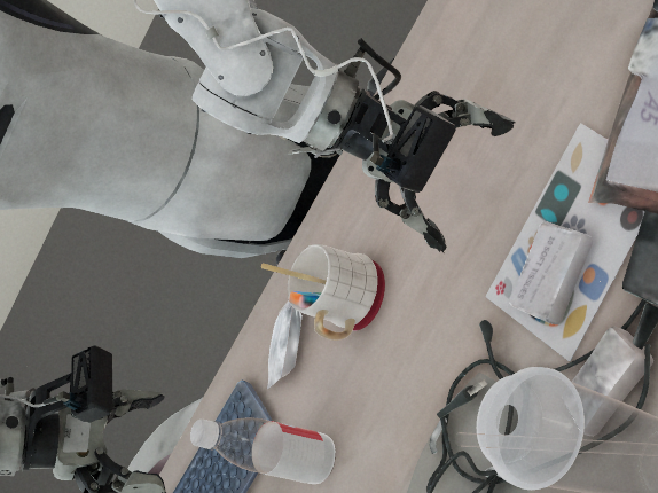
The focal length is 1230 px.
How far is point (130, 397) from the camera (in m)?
1.324
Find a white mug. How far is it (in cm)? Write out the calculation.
Location: (338, 299)
Opposite edges: (287, 279), (372, 304)
Apparent span = √((372 - 287)² + (304 - 279)²) = 89 px
Real span ≈ 10.6 cm
Distance = focal length · real span / apparent span = 1230 · 10.6 / 89 = 146.5 cm
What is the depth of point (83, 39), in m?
1.450
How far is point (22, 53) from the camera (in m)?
1.341
